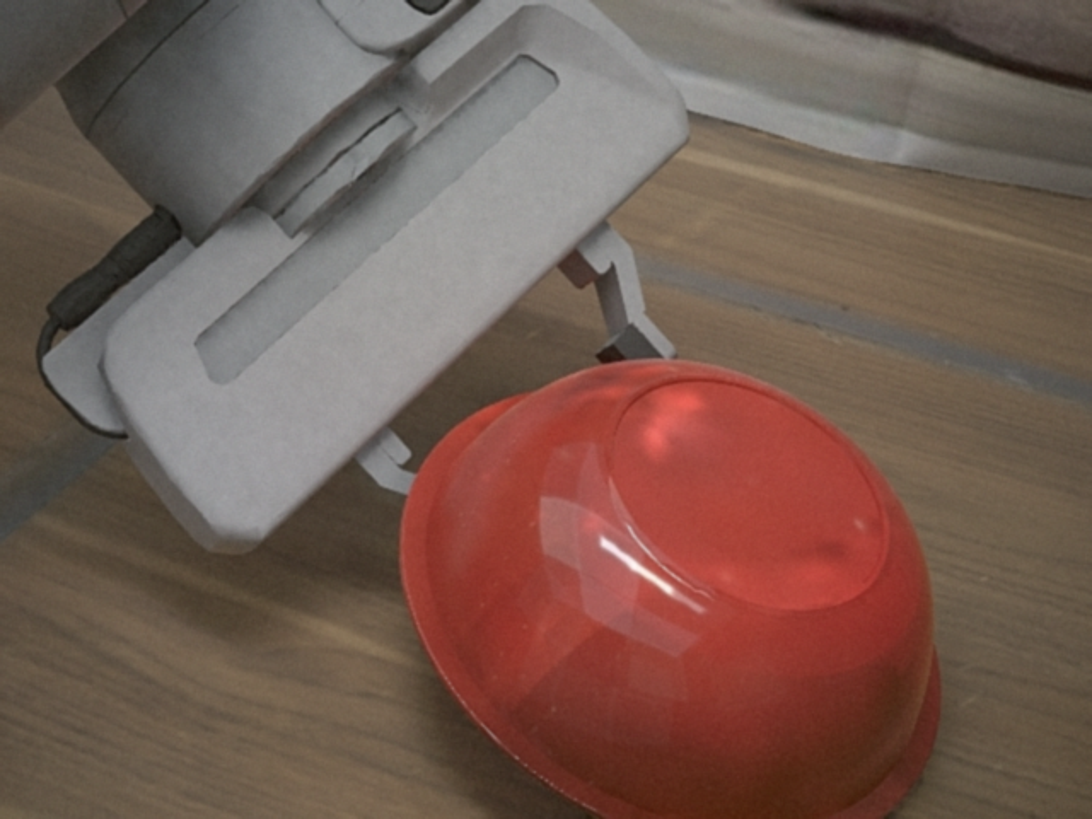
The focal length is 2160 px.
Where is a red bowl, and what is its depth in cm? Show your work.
Location: (707, 516)
Opposite edges: (402, 588), (931, 588)
Size in the image = 931 - 402 = 529 px
Real size: about 14.5 cm
Distance from the camera = focal length * real size / size in the image = 2160 * 14.5 / 529 = 59.2 cm
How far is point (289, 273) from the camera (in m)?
0.622
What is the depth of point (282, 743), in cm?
60.4
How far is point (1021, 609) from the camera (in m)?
0.675
